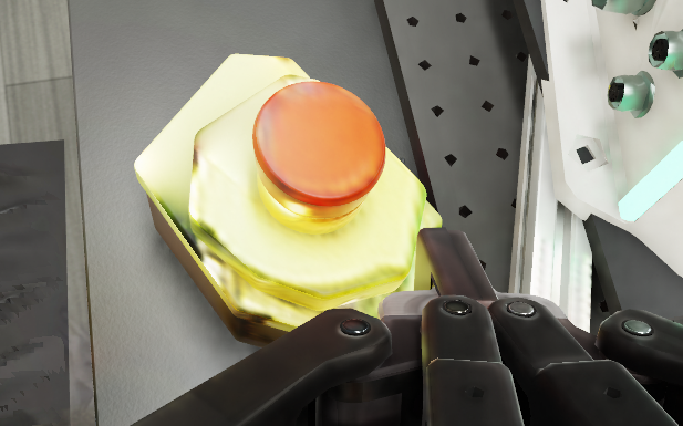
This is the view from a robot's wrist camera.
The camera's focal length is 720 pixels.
From where the picture was taken, the spot at (576, 292) is about 0.28 m away.
From where the picture was taken, the spot at (157, 324) is about 0.30 m away.
By my estimate, the spot at (540, 21) is 0.32 m from the camera.
The spot at (651, 142) has a depth from the camera of 0.27 m.
From the lens, the spot at (664, 332) is about 0.12 m away.
The spot at (252, 118) lies at roughly 0.25 m from the camera.
The segment joining the spot at (540, 21) and the spot at (252, 118) has a length of 0.15 m.
The estimated depth of the spot at (208, 366) from the camera is 0.29 m.
